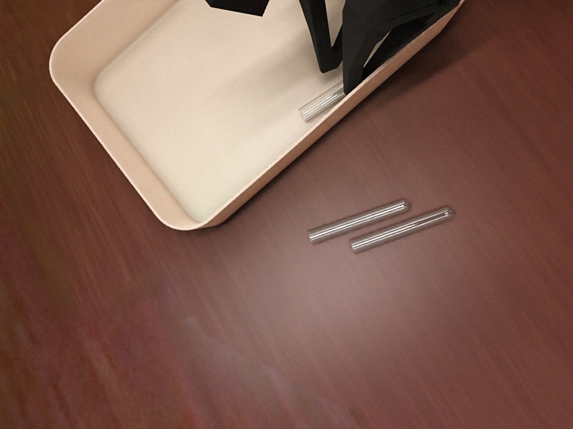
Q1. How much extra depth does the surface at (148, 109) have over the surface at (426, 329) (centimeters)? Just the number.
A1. 4.6

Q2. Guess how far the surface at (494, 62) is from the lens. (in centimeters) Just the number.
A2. 26.3

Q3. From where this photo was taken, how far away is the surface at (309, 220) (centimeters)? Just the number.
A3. 26.9

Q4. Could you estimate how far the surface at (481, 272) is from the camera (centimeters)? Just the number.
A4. 24.8

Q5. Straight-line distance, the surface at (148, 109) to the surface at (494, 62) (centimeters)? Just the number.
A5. 26.1

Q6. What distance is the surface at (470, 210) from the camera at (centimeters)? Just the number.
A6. 25.3

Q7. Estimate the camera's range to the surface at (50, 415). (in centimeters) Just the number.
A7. 28.1

